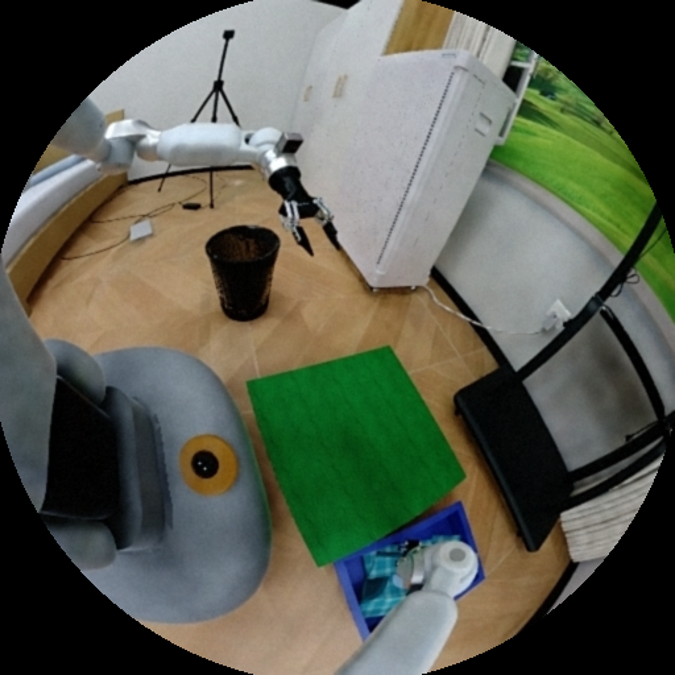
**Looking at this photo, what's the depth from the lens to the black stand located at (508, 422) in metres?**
0.669 m

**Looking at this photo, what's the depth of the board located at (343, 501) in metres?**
0.440 m

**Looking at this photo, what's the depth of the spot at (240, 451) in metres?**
0.326 m

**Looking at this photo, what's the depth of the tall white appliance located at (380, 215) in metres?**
0.833 m

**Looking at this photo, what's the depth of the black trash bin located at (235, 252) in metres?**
0.761 m

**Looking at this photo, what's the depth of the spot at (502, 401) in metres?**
0.726 m

